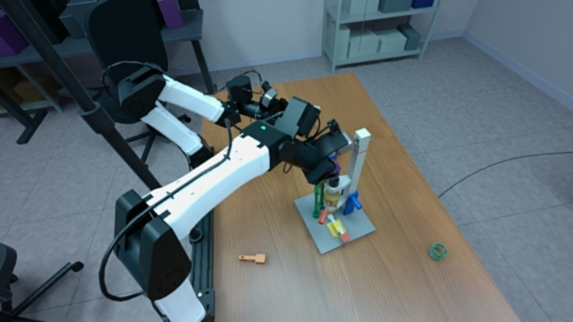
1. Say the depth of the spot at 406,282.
Approximately 68.8 cm.
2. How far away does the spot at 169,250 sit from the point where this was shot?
Approximately 30.6 cm.
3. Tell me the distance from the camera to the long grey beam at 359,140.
Approximately 59.3 cm.
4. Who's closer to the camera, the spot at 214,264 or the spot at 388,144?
The spot at 214,264.
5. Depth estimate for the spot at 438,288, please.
Approximately 67.6 cm.
